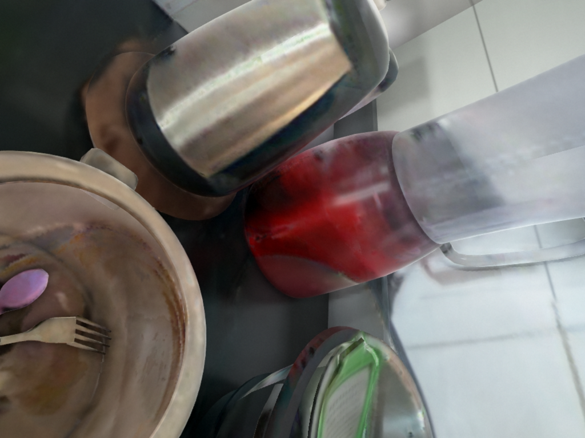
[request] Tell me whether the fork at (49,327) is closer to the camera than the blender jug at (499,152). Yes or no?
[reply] yes
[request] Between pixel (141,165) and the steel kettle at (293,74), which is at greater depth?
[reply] pixel (141,165)
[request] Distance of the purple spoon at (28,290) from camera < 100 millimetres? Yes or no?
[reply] no
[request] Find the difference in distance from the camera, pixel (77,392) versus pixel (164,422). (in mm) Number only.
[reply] 102
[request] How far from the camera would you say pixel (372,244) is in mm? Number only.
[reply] 517
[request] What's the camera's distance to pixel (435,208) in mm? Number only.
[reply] 468
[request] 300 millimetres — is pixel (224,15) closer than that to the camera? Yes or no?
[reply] no
